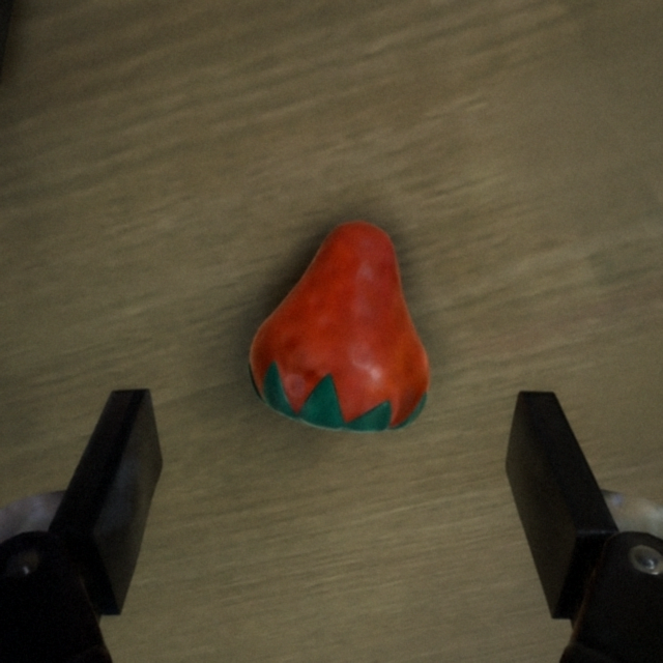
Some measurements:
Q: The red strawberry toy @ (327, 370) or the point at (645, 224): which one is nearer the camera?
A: The red strawberry toy @ (327, 370).
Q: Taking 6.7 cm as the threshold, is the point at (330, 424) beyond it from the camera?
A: Yes.
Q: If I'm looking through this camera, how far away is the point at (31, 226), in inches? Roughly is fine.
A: Around 7 in.
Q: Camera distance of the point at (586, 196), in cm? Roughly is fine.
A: Around 17 cm.
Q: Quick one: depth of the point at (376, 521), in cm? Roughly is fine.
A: Around 23 cm.
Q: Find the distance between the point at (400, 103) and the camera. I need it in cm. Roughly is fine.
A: Around 15 cm.
